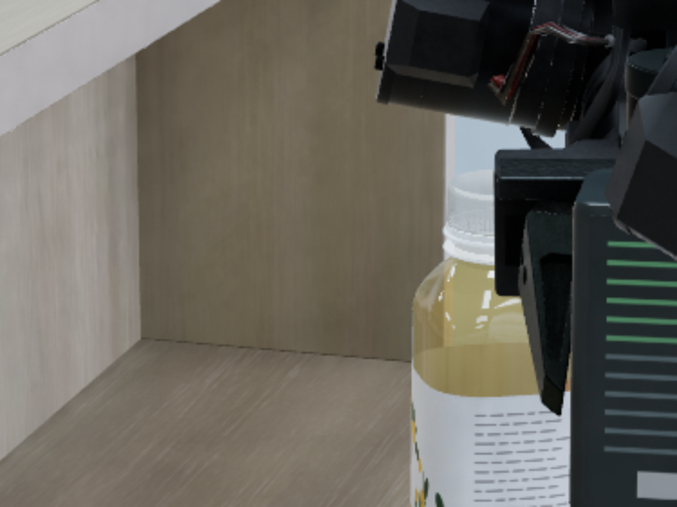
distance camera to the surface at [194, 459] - 1.40 m.
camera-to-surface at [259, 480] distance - 1.37 m.
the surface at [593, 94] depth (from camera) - 1.05 m.
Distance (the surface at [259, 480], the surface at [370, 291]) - 0.18 m.
